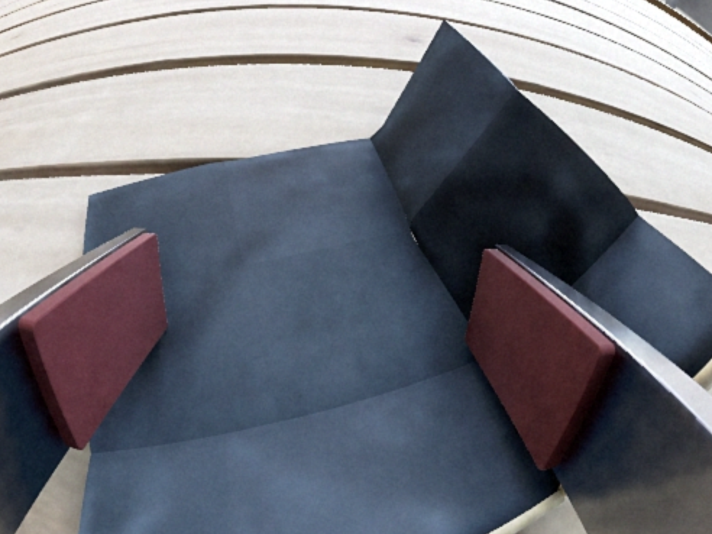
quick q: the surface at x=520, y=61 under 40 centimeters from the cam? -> yes
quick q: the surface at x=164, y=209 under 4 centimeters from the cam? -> no
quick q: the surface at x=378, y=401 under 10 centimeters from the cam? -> yes
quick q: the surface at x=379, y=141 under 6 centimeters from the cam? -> no
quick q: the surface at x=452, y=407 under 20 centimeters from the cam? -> yes
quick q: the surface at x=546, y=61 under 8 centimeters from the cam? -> no
